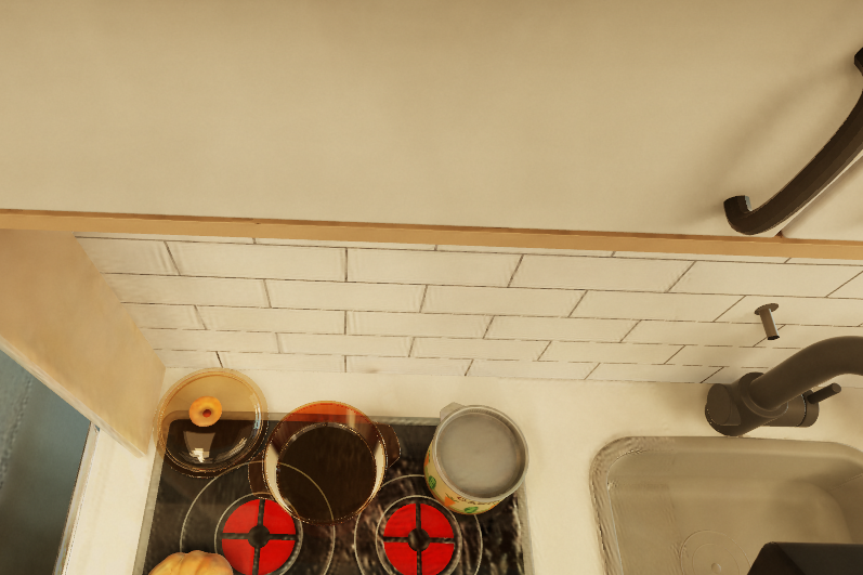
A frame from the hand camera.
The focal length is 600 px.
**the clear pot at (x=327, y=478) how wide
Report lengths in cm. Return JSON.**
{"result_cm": 8.6}

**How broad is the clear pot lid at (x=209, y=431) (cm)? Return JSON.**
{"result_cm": 8.8}

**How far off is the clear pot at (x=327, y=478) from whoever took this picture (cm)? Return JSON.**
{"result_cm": 44.6}

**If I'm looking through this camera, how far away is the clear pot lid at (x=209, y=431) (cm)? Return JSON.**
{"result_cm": 44.4}

